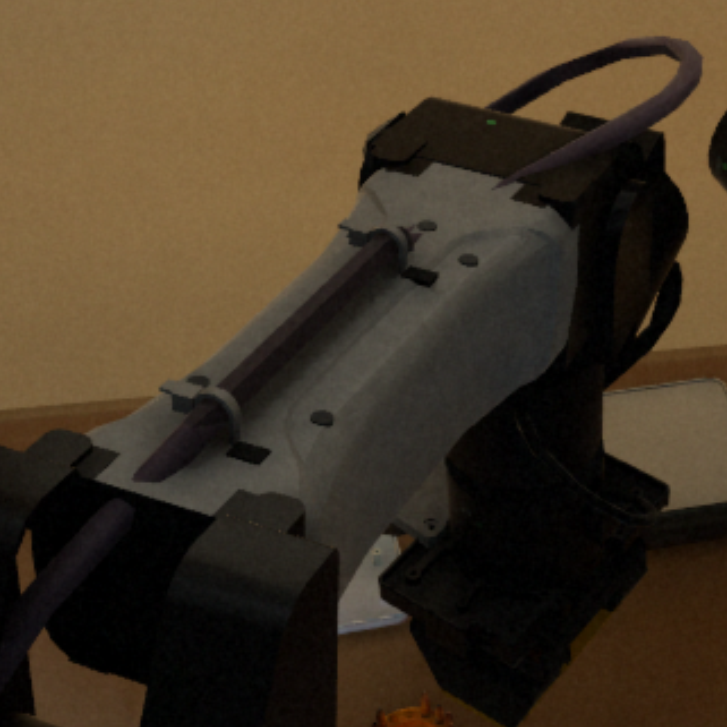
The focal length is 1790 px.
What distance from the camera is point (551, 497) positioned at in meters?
0.616

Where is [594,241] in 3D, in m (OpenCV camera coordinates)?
(0.068, -0.036, 0.527)

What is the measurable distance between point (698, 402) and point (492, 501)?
38.8 centimetres

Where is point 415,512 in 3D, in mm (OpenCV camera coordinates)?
(19, 56, 670)

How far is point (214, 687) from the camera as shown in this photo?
0.350 meters

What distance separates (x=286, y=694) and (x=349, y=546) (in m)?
0.070

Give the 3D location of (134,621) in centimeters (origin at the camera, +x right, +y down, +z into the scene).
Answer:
(-5.1, 5.7, 39.9)

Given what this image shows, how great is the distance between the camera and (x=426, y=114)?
547mm

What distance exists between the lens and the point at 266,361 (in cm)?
40.7

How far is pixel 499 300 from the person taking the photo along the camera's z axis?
0.479 meters

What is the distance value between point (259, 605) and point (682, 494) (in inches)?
23.88

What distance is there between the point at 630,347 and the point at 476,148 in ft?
0.498

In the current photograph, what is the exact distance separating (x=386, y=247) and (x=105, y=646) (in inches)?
4.87

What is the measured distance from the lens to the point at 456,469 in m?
0.629

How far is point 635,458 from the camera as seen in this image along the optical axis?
3.106 ft

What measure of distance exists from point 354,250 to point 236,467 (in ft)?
0.350

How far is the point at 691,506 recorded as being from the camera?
0.917 m

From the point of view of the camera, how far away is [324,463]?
1.305 feet
